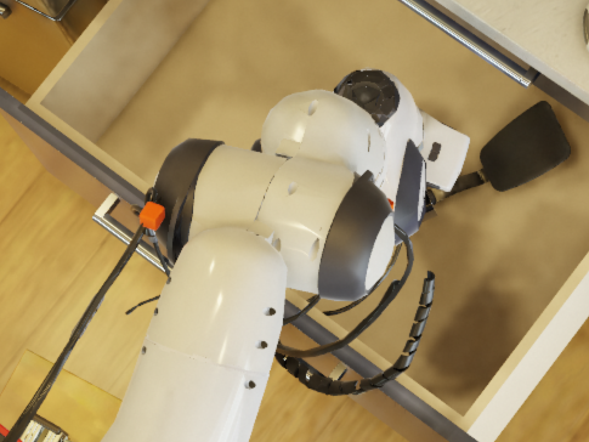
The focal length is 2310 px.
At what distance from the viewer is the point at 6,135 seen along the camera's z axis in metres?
3.31

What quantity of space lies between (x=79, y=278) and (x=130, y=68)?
1.781 ft

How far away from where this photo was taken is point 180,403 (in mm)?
1910

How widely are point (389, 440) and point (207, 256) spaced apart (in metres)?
1.27

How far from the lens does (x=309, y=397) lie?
3.17 m

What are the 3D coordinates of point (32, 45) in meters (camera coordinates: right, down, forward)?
(-0.330, -0.221, 2.914)

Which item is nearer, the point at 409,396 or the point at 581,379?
the point at 409,396

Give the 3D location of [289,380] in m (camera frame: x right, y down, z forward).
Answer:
(-0.007, 0.220, 3.178)

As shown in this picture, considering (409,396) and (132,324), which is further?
(132,324)

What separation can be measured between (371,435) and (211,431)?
4.098ft

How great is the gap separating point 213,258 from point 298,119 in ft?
0.66

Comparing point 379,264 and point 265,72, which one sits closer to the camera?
point 379,264

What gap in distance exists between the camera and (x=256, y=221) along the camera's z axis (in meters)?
1.98

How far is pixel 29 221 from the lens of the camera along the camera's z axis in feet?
10.75

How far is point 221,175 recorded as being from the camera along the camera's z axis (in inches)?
78.83

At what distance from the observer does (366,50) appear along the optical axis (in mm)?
2834

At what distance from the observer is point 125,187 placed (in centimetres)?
254.4

